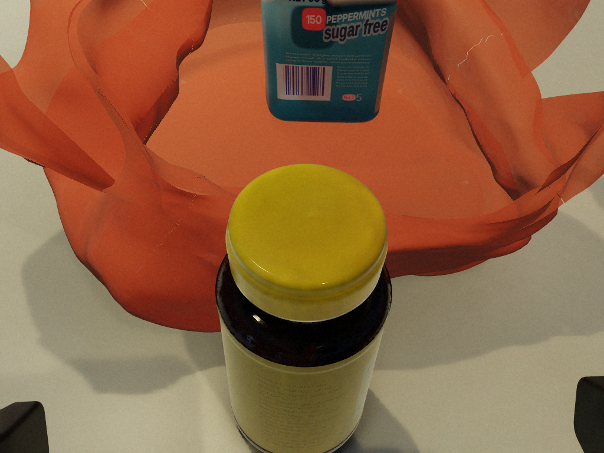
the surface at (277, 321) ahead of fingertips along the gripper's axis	0.064 meters
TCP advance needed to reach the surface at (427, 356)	0.142 meters
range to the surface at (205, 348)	0.265 meters
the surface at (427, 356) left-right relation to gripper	right
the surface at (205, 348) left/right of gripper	left
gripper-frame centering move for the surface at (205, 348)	0.031 meters to the left; 0.053 meters down
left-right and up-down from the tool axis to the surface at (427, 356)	0.057 meters to the right; 0.056 meters down
